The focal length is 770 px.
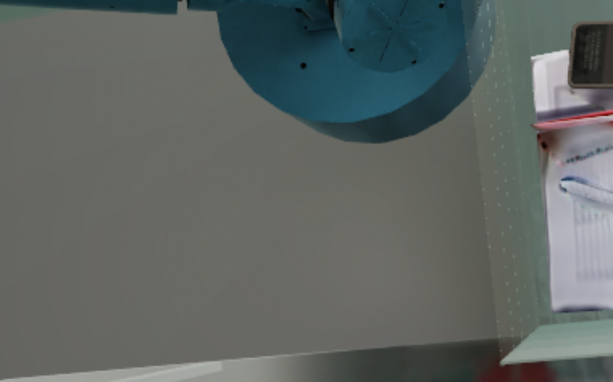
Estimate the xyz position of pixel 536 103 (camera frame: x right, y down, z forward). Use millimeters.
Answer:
(255, -97, 828)

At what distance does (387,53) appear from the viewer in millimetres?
515

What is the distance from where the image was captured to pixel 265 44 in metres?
1.583

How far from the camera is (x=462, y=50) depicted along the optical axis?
1.443m

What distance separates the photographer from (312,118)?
152.9 centimetres

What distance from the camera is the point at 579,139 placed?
0.799 metres

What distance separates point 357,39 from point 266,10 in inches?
44.40

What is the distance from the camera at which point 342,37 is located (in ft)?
1.644

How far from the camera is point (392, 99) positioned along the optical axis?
1.475 metres

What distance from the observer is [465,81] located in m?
1.574

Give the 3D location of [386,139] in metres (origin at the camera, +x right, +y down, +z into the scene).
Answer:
(0.176, -0.114, 1.678)

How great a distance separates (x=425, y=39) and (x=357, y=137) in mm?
1155

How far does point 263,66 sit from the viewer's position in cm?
157.9

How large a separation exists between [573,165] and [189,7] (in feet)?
1.530

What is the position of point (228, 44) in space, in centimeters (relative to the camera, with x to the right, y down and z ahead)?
(-15.6, -30.0, 161.2)
